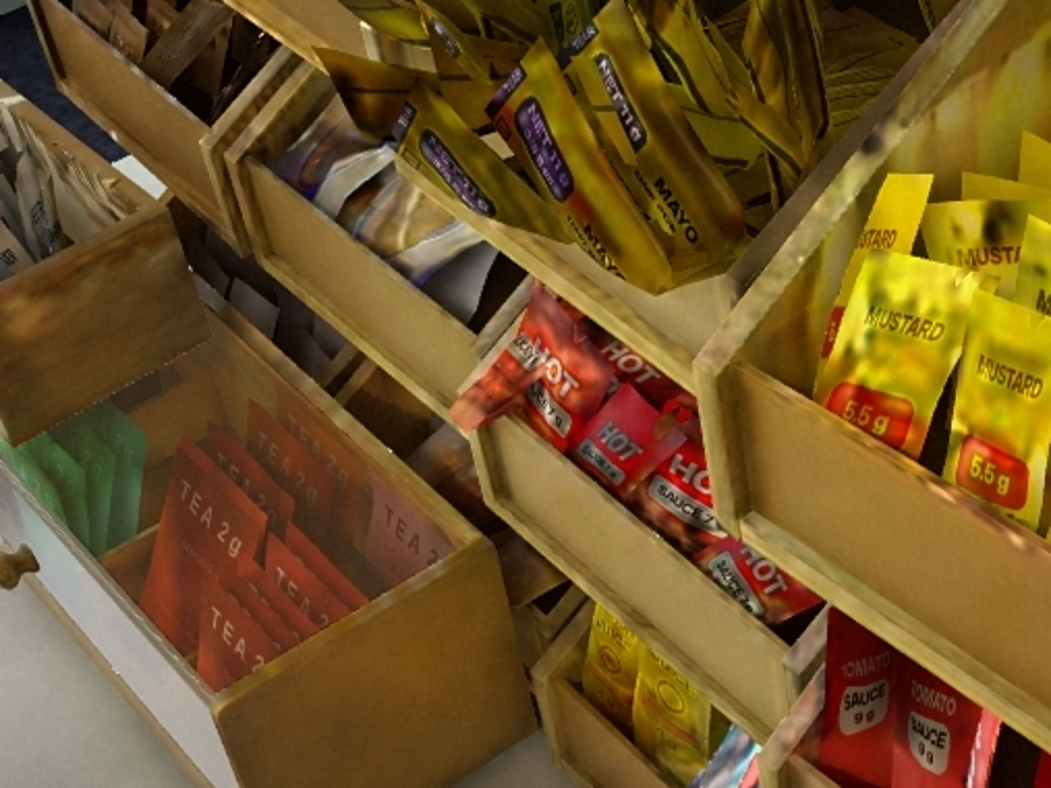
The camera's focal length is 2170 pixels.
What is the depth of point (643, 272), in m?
0.476
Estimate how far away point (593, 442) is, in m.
0.636
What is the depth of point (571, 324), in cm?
64.4
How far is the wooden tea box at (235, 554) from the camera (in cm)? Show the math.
Real span ≈ 19.4 cm
Endpoints: (95, 403), (451, 785)
Apparent span = √((451 − 95)² + (785 − 403)²) = 522 px
Distance = focal length × real span / apparent span = 2170 × 19.4 / 522 = 80.6 cm
